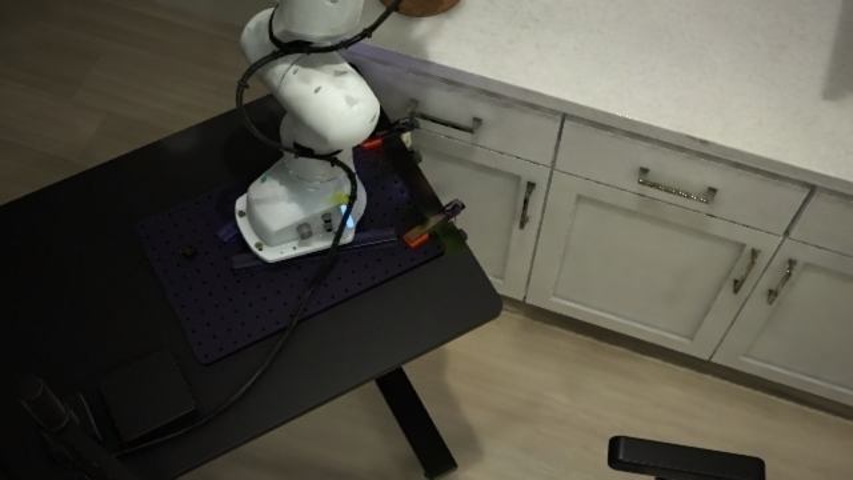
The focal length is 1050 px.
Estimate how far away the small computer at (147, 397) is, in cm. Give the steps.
Actual size: about 11.9 cm
Edge pixels: (112, 415), (183, 381)
Size in the image = sqrt((183 - 112)^2 + (415 - 381)^2) = 79 px
Distance from the camera = focal length * actual size / size in the image = 1050 * 11.9 / 79 = 158.2 cm
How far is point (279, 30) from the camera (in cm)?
143.0
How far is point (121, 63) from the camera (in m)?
3.101
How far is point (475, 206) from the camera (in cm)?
232.6
